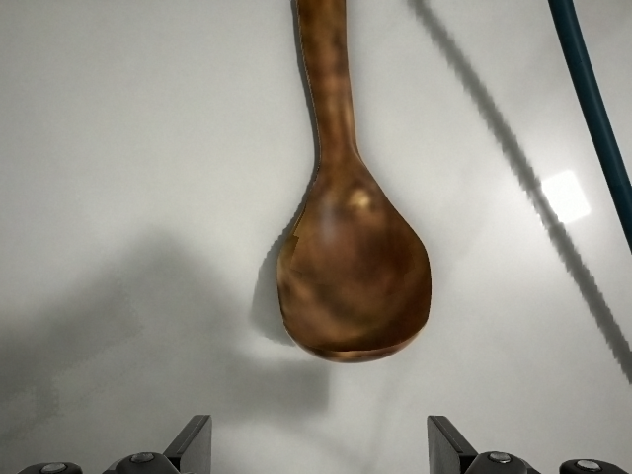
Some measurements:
**Question:** Work out how far left or right the dark teal cable is from the claw.
Options: left 12.3cm | right 12.3cm
**Answer:** right 12.3cm

**Question:** Need depth of the dark teal cable from the camera.
Options: 21.9cm | 11.8cm
**Answer:** 21.9cm

**Question:** The brown wooden ladle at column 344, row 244: still ahead of the fingertips after they advance 6cm in the direction they face?
Options: No | Yes
**Answer:** Yes

**Question:** How far is the point at column 178, row 68 from my fingertips?
Options: 22.4cm | 40.1cm | 71.8cm
**Answer:** 22.4cm

**Question:** tcp to the point at column 583, row 160 along the approach axis, how far
Options: 9.9cm | 6.3cm
**Answer:** 9.9cm

**Question:** Is the gripper pointing at the brown wooden ladle tightly enough, meaning within 4cm?
Options: No | Yes
**Answer:** No

**Question:** Give me the side offset to the point at column 557, row 370, measured from the fingertips.
Options: left 13.1cm | right 13.1cm
**Answer:** right 13.1cm

**Question:** Relative to my fingertips, how far to the side is the point at column 583, row 160?
Options: left 14.4cm | right 14.4cm
**Answer:** right 14.4cm

